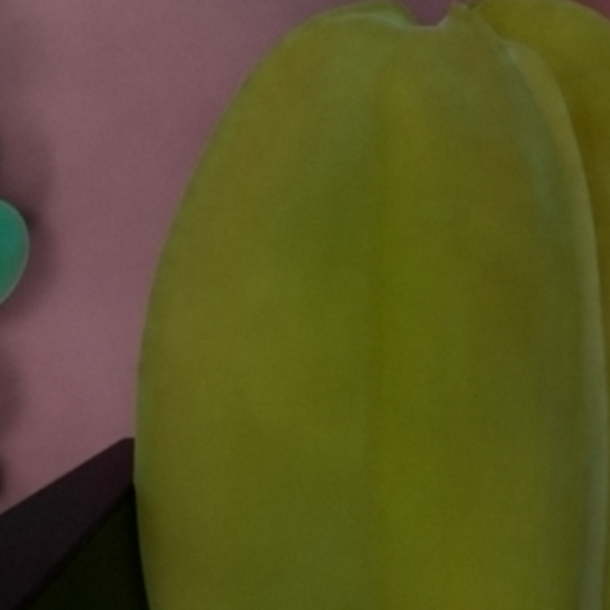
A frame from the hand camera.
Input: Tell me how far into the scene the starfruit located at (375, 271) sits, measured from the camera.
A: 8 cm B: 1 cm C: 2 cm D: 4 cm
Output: A
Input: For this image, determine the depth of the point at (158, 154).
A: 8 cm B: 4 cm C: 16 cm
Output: C
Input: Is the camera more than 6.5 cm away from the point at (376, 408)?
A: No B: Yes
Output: B
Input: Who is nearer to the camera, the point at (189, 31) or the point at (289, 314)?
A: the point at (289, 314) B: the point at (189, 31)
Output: A
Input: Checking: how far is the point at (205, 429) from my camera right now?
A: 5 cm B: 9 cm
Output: B
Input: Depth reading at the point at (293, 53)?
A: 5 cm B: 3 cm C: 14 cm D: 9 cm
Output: D
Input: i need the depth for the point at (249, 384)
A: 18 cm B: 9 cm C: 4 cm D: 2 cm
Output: B
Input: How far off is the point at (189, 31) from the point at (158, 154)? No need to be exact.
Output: 2 cm
